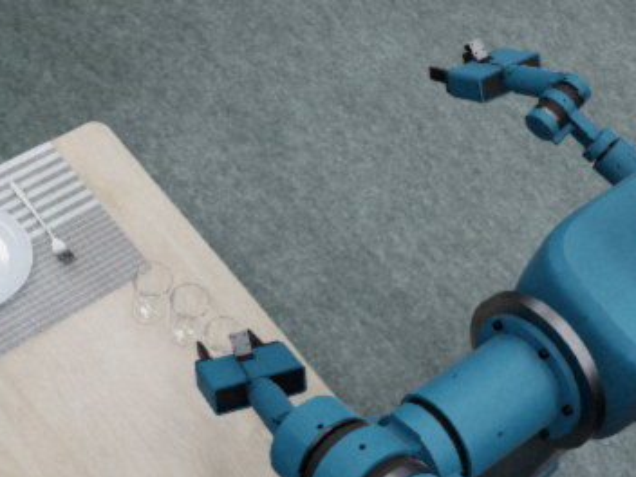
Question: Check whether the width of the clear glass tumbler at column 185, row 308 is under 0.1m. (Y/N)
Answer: Y

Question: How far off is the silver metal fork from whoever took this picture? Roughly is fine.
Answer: around 1.9m

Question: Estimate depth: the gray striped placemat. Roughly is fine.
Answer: around 1.8m

